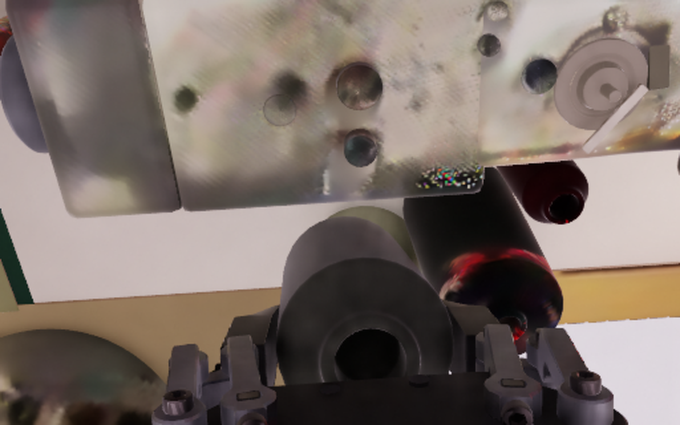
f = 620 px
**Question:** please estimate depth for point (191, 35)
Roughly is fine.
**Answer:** The camera is 31 cm from point (191, 35).

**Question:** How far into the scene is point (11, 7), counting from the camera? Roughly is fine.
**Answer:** Its depth is about 30 cm.

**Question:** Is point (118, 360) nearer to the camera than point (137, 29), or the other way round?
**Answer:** Looks like point (137, 29).

